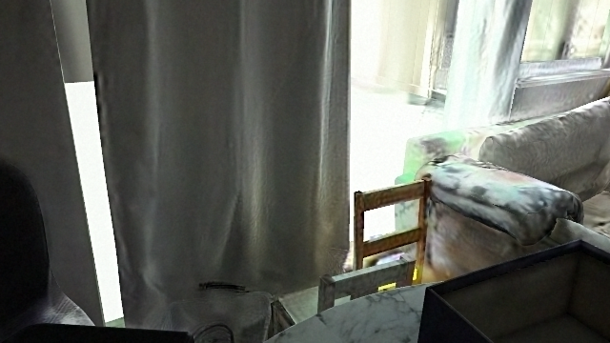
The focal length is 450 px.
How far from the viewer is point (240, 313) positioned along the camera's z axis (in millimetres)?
1535

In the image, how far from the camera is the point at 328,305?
108.0 centimetres

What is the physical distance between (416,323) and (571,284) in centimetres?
22.3

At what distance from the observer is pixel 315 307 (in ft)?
4.46

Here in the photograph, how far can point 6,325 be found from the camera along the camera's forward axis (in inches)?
39.63

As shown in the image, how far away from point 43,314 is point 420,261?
44.53 inches

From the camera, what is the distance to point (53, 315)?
1.02 m

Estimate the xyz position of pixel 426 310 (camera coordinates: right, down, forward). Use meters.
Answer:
(0.137, 0.156, 0.511)

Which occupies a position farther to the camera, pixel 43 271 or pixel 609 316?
pixel 43 271

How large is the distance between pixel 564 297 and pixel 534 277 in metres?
0.09

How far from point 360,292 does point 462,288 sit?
2.019ft

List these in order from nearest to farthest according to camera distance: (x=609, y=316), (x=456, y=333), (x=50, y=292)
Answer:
(x=456, y=333)
(x=609, y=316)
(x=50, y=292)

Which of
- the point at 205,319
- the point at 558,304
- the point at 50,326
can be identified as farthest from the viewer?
the point at 205,319

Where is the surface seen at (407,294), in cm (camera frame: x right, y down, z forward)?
(15.3, 18.5, 68.1)

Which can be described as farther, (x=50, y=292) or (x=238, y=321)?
(x=238, y=321)

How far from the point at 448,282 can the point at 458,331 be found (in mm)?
64

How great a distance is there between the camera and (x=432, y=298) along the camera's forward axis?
499 millimetres

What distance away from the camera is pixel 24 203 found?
111.6 centimetres

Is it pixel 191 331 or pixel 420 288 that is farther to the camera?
pixel 191 331

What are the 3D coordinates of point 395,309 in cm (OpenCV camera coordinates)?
(12.9, 19.7, 64.9)

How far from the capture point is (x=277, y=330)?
54.90 inches

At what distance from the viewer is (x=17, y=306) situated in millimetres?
1059

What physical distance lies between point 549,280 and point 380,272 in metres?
0.55
